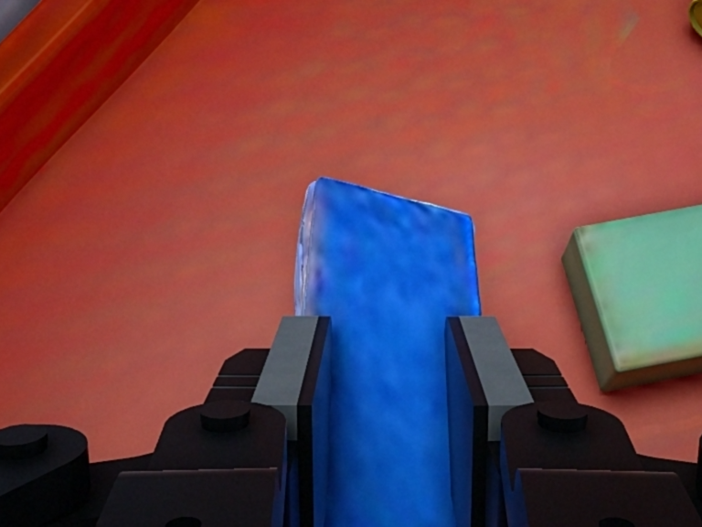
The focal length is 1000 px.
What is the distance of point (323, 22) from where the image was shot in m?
0.222

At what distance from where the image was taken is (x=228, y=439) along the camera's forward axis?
95 millimetres

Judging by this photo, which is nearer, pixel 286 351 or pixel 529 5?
pixel 286 351

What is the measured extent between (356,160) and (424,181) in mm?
15

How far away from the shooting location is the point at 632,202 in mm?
204

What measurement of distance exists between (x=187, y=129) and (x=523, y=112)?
7.1cm

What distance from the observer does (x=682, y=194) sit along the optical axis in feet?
0.671

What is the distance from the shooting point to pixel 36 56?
20.3 cm

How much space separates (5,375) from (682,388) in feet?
0.424

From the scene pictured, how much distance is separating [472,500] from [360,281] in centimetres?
4.7

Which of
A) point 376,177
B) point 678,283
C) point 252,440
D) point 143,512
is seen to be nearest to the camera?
point 143,512

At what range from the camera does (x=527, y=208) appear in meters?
0.204

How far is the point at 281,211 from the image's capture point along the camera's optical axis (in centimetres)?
20.5

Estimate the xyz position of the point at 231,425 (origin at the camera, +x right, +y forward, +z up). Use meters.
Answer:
(-0.012, 0.097, -0.016)

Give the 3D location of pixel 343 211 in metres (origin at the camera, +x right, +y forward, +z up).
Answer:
(-0.001, 0.152, 0.008)

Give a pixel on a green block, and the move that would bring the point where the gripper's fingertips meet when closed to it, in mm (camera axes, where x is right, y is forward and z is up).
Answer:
(689, 264), offset (57, 45, 19)

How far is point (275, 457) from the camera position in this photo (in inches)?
3.59

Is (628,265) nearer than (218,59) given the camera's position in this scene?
Yes
